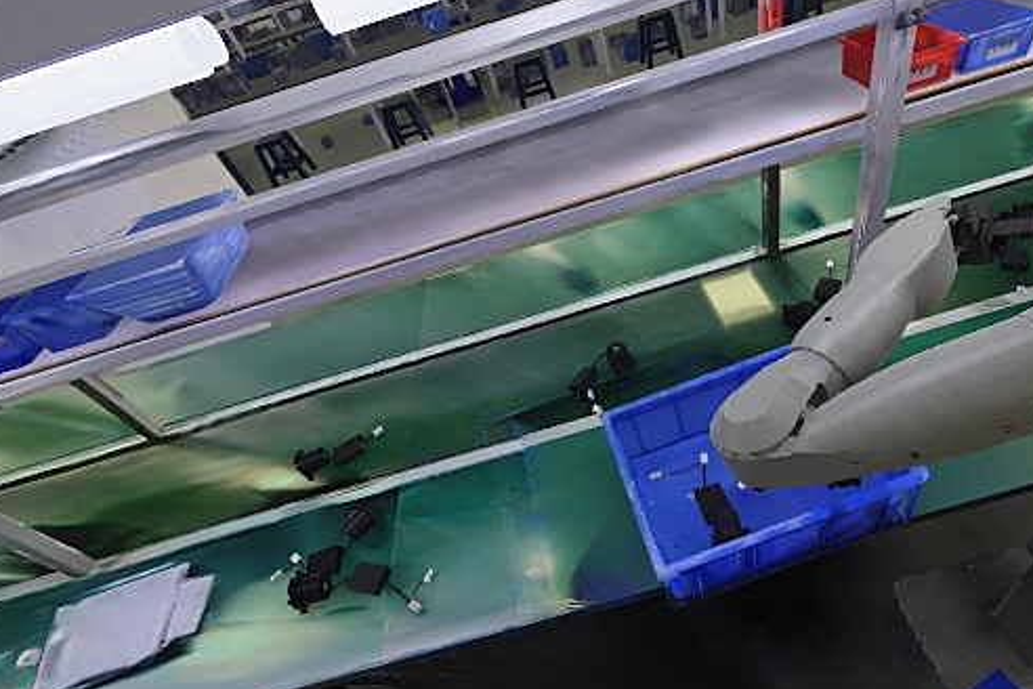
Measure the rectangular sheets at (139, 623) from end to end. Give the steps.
Physical size ≈ 38.6 cm
Edges: (42, 658), (207, 600)
Size in pixels = √((207 - 42)² + (658 - 600)²) = 175 px
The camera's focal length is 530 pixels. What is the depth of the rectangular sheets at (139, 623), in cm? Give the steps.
Depth = focal length · physical size / size in pixels = 530 · 38.6 / 175 = 116.9 cm
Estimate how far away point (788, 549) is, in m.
0.934
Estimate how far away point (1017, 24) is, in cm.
86.5
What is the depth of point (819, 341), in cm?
66.0
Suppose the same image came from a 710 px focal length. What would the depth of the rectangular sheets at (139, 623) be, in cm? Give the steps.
Depth = focal length · physical size / size in pixels = 710 · 38.6 / 175 = 156.6 cm
